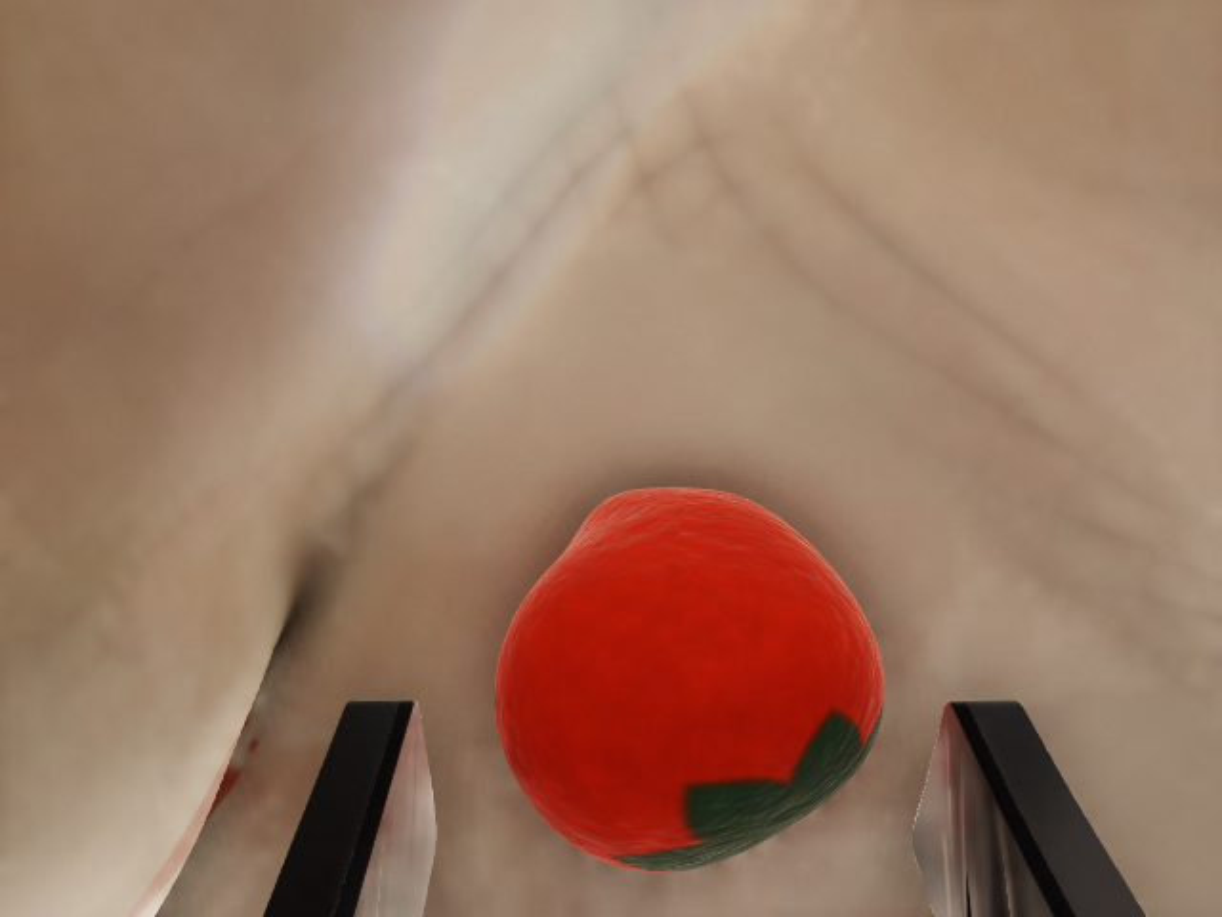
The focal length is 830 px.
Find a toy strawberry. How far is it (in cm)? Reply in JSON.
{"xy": [716, 663], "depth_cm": 7.0}
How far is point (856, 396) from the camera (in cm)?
11.4
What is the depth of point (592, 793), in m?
0.072
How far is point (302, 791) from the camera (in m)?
0.114
